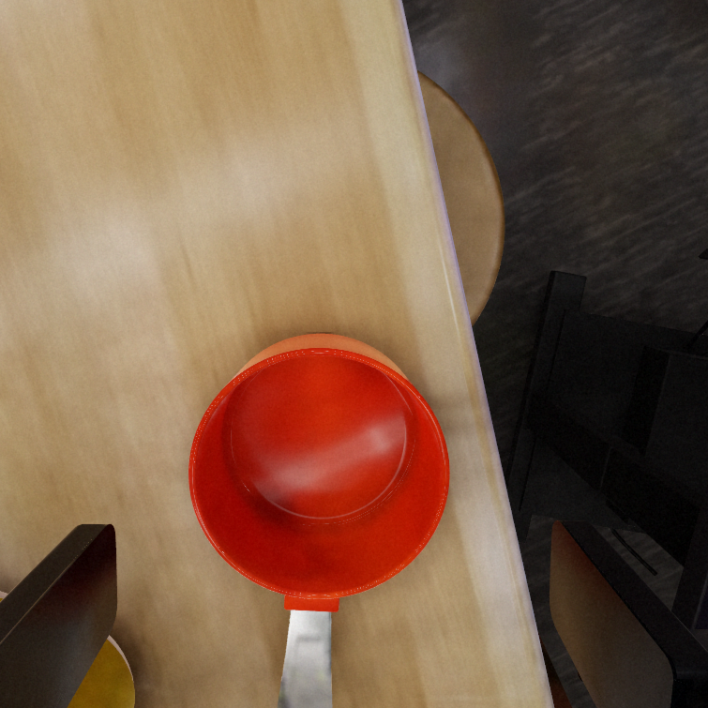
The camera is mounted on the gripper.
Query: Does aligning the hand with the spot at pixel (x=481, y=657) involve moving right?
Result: yes
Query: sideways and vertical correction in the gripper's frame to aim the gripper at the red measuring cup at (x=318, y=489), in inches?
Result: 0.2in to the left, 0.7in down
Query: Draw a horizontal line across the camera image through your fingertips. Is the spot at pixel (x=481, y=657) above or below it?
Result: below
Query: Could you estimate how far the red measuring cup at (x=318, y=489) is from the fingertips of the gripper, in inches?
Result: 2.5in
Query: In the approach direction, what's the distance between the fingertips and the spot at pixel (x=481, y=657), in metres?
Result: 0.065m
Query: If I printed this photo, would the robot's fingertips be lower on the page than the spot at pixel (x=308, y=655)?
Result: no
